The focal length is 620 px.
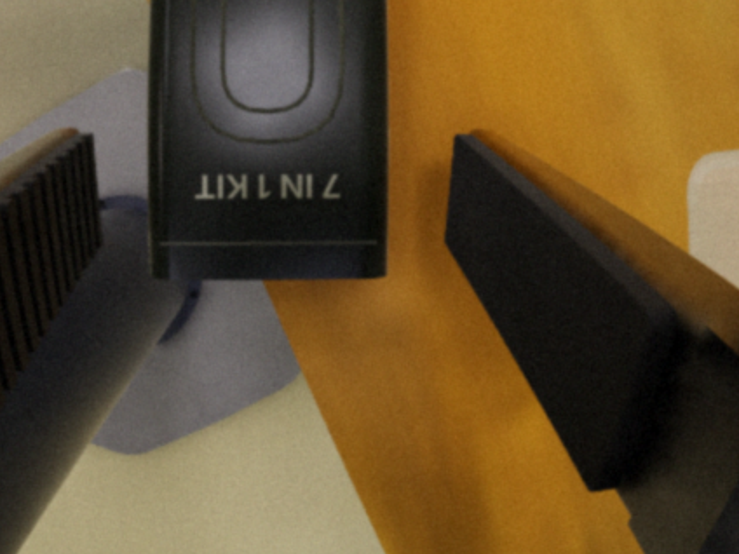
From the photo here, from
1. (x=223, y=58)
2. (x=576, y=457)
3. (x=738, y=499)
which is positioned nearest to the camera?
(x=738, y=499)

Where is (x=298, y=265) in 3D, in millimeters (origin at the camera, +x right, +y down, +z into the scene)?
(-13, -2, 111)

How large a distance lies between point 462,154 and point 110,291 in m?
0.425

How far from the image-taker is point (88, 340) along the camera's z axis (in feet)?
1.242

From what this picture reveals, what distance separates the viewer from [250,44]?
0.103m

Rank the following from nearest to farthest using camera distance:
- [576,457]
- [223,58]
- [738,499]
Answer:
[738,499] < [576,457] < [223,58]

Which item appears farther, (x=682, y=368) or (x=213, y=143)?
(x=213, y=143)

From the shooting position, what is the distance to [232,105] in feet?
0.343

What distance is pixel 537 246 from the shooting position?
0.228ft

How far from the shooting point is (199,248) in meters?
0.108

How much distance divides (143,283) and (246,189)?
1.595 feet

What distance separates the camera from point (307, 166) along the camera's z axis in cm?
10.8

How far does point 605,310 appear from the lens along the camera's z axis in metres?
0.054

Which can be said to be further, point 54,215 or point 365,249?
point 365,249

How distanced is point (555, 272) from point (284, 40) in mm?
67

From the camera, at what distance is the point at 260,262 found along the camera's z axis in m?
0.110

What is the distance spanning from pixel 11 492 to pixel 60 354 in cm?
11.0

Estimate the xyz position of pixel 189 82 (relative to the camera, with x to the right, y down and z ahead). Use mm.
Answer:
(-32, -34, 103)

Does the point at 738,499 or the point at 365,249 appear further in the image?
the point at 365,249

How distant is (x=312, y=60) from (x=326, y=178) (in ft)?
0.071

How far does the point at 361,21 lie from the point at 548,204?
0.183 ft

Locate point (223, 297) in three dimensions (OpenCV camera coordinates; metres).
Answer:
(-0.194, 0.028, 0.812)

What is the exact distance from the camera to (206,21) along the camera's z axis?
3.97 inches
